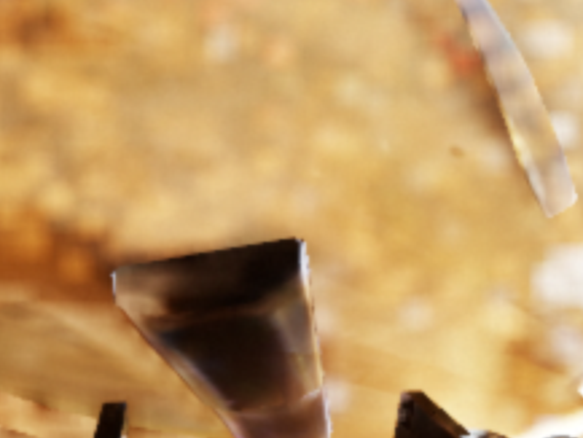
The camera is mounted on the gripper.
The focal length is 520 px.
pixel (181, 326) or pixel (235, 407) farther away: pixel (235, 407)
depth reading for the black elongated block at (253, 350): 18 cm
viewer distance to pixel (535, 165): 16 cm
